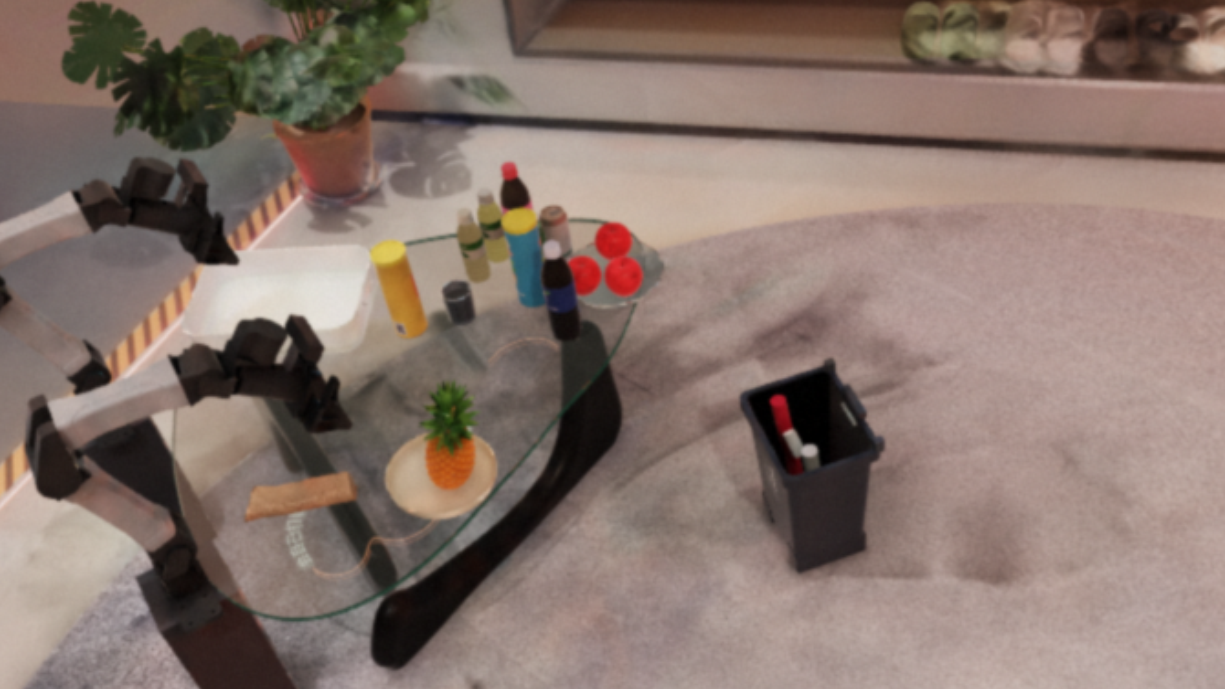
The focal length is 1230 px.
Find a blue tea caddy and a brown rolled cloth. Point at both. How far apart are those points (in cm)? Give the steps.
Blue tea caddy: at (529, 253), depth ≈ 236.6 cm
Brown rolled cloth: at (333, 492), depth ≈ 213.7 cm
Offset across the image ≈ 55.7 cm
Depth offset = 236.6 − 213.7 = 22.9 cm
Total distance = √(offset across the image² + depth offset²) = √(55.7² + 22.9²) = 60.2 cm
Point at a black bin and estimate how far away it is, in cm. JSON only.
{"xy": [812, 479], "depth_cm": 219.8}
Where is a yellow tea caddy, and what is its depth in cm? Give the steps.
Pixel: (401, 282)
Opposite edges: (383, 241), (416, 337)
Span in the image = √((416 − 383)² + (337 − 241)²) = 102 px
True span ≈ 20.7 cm
Distance = focal length × true span ÷ span in the image = 1230 × 20.7 ÷ 102 = 249.6 cm
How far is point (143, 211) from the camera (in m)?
2.15
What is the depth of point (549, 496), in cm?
256.3
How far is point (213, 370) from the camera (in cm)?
180.9
